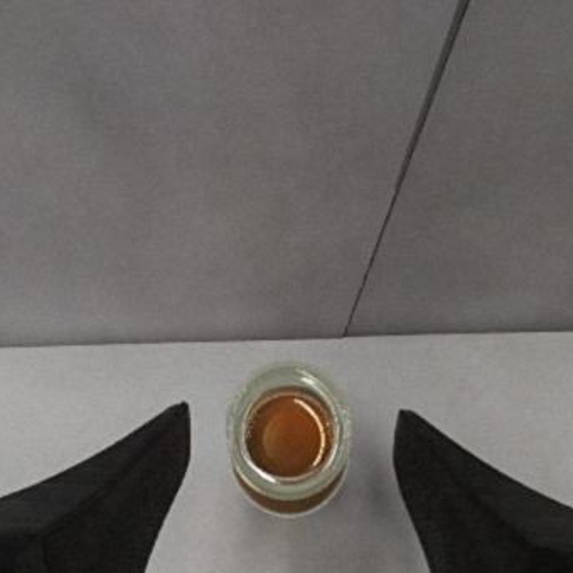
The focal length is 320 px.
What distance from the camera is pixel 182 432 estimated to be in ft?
0.35

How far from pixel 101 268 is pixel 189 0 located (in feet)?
0.53

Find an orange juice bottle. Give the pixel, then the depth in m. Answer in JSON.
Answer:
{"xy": [314, 432], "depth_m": 0.127}

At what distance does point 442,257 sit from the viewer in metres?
0.21

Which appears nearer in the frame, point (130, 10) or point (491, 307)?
point (130, 10)

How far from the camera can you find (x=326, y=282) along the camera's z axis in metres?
0.23

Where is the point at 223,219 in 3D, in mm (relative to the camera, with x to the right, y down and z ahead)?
(-33, -35, 176)

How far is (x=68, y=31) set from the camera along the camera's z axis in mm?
107

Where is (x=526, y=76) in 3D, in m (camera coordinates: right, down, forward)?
(0.090, -0.077, 0.120)

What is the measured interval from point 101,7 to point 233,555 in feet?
0.97

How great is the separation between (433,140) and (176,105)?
108mm

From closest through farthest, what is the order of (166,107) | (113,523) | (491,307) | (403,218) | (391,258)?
(113,523) < (166,107) < (403,218) < (391,258) < (491,307)

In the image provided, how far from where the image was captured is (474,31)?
0.357 ft

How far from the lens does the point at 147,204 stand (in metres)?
0.17

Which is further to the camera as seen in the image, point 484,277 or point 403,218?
point 484,277

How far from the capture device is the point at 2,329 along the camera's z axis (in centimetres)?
28.0

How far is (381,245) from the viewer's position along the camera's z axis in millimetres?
199

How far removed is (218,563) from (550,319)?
33.5cm
